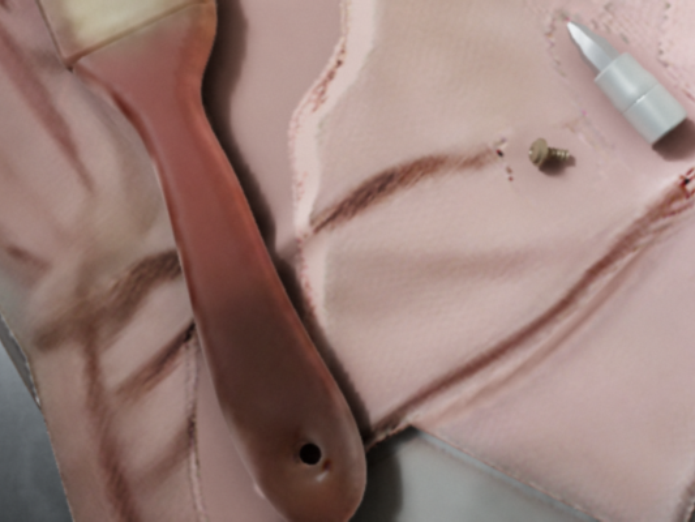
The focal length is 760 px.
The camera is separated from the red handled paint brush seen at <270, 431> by 0.17 metres.
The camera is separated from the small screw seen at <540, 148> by 0.17 metres.
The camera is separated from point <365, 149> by 0.18 metres.
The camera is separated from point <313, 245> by 0.18 metres.
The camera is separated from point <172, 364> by 0.18 metres.
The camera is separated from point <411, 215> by 0.18 metres.
